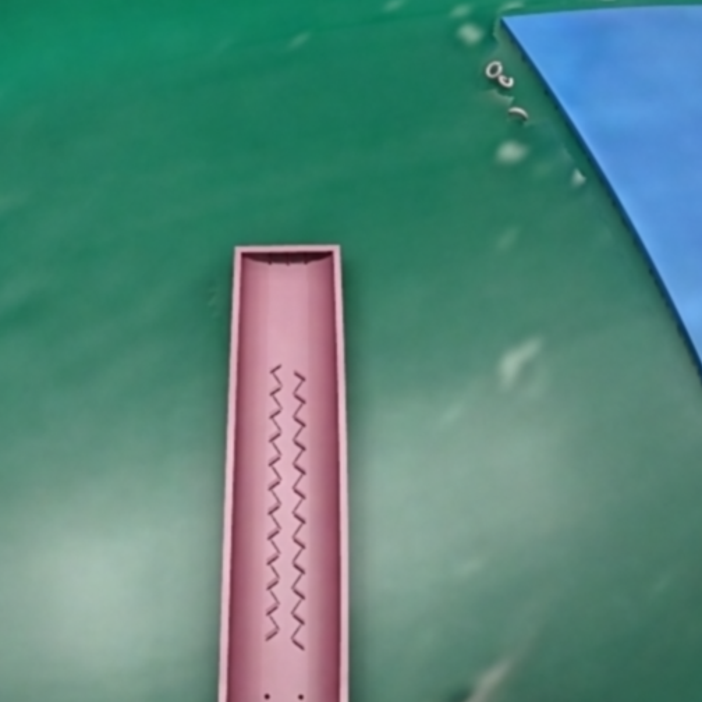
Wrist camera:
> Point (x=457, y=77) farther than point (x=94, y=497) by?
7.2 centimeters
> Say the depth of point (x=407, y=223).
20.2 centimeters
> From where this photo was taken, how far away is point (x=667, y=192)?
21.4 centimeters
> i need the depth for point (x=269, y=42)
23.1 centimeters
> Of point (x=497, y=89) and point (x=100, y=380), which one is farther from the camera?
Point (x=497, y=89)
